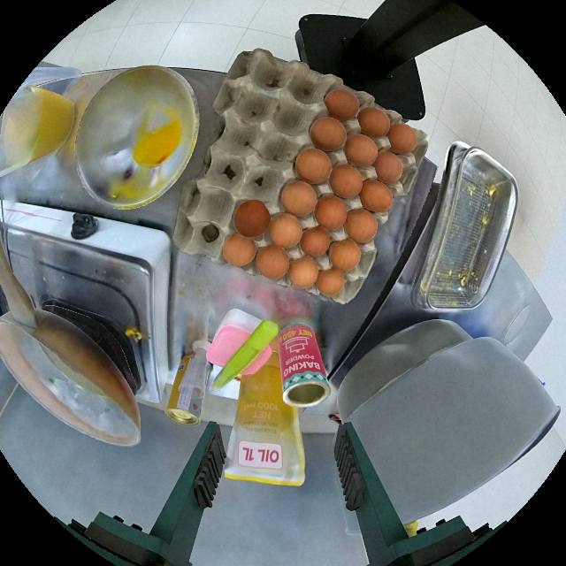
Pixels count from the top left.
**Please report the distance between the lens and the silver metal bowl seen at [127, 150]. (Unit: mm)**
241

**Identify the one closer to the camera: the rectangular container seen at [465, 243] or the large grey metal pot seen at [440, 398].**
large grey metal pot

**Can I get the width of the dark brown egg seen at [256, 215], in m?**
0.047

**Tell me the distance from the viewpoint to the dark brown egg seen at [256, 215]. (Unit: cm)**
26.4

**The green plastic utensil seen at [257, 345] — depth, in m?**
0.332

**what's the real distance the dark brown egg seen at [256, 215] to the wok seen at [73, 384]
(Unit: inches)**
19.3

